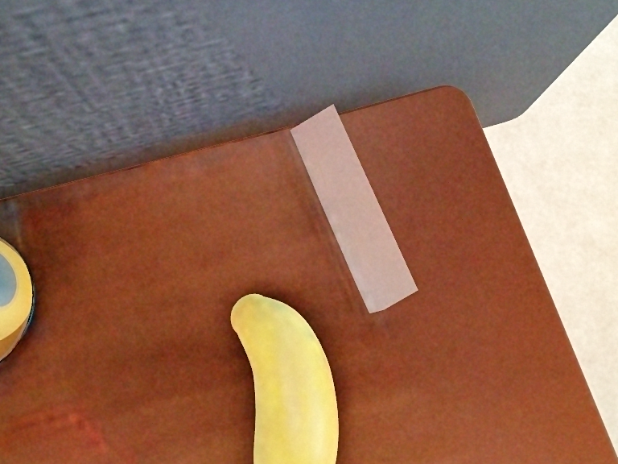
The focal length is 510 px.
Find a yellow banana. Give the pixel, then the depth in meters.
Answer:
(293, 359), 0.189 meters

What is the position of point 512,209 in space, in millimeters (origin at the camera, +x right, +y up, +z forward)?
(93, 10, 231)

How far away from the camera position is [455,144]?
23.8cm

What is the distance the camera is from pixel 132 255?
221mm

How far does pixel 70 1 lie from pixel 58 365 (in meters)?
0.143

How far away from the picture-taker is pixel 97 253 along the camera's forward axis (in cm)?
22.1

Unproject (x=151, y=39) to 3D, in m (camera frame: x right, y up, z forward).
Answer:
(-0.052, 0.064, 0.168)

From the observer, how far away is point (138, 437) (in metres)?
0.204

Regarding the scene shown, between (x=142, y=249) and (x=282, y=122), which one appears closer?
(x=142, y=249)

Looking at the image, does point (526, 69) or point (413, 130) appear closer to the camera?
point (413, 130)

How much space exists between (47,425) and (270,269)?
0.109m

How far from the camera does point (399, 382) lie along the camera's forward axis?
8.34 inches

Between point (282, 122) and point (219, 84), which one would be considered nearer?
point (219, 84)

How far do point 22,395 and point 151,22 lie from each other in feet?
0.512

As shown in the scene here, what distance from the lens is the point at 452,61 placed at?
9.78 inches

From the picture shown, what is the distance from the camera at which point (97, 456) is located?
202 mm

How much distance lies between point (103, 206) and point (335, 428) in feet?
0.451

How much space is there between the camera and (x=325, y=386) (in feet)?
0.622
